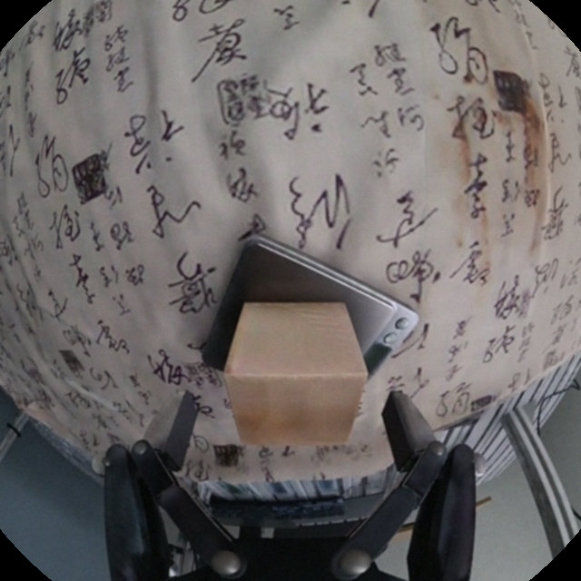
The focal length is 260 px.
Operator: camera to the black keyboard at (331, 510) distance pls
Use mm.
Robot: 356 mm.
Operator: camera to point (179, 93) distance pls
Use mm.
Robot: 110 mm.
Operator: camera to point (364, 423) distance pls
Use mm.
Robot: 238 mm.
Operator: camera to point (394, 251) distance pls
Use mm.
Robot: 154 mm.
Operator: Lining up with point (394, 251) — what's the left/right and up/down move for the gripper? Use mm.
Robot: Right: 66 mm, up: 54 mm.
Operator: Compute the lateral displacement of the black keyboard at (331, 510) from the center of the fingertips. Use mm.
Robot: Right: 78 mm.
Operator: In the wrist image, what vertical offset does the black keyboard at (331, 510) have from the end effector's pointing axis? Use mm.
Robot: Down: 425 mm.
Operator: Point (364, 423) is the target. How far do I shift sideways and vertically to align? Use mm.
Robot: Right: 78 mm, down: 129 mm.
